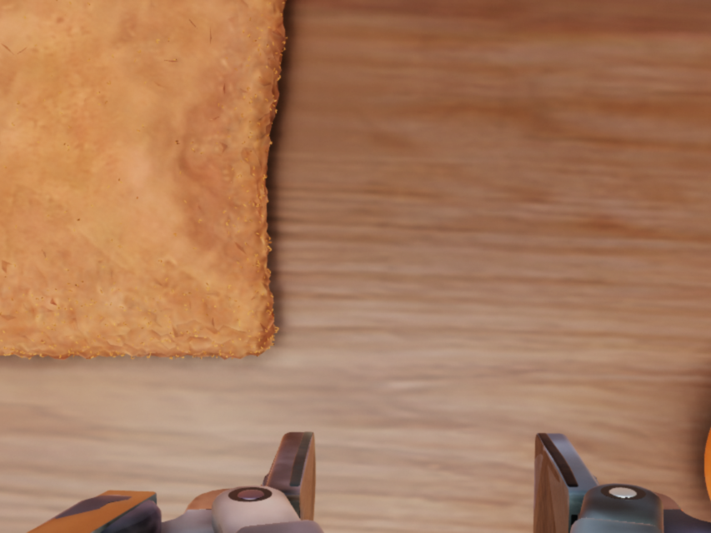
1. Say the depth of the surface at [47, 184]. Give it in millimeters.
321 mm.
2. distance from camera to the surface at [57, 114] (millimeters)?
317 mm.
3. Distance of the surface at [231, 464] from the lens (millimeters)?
343 mm.
